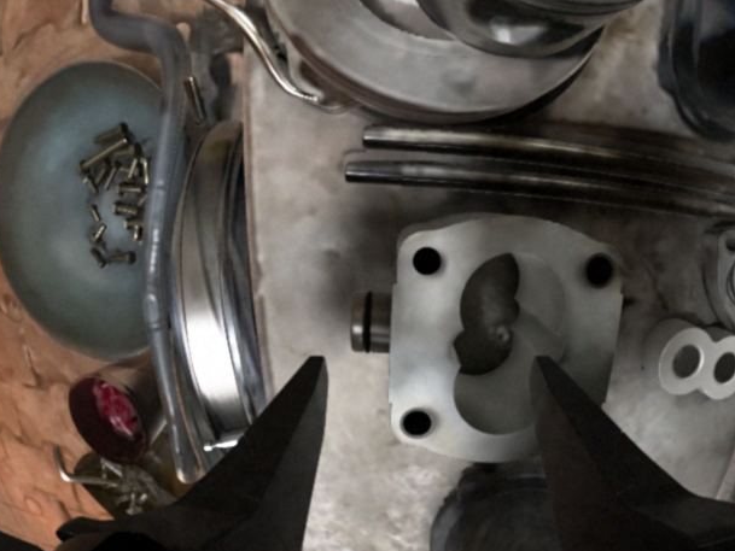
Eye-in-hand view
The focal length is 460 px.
Compute the distance along the gripper's forward axis from the finger tips to the figure eight bushing located at [705, 365]. Measure in cm. 7.2 cm
my fingertips and the grey pump housing located at [549, 293]: how far apart? Measure in cm. 8.8 cm
Give the along-axis distance from the fingertip plane to the long metal rod located at [677, 200]. Measure in cm. 12.0 cm
The figure eight bushing located at [705, 365], relative to the gripper: left side or right side? Right
Lateral offset, tool tip to the long metal rod located at [677, 200]? Measure in cm. 14.3 cm right
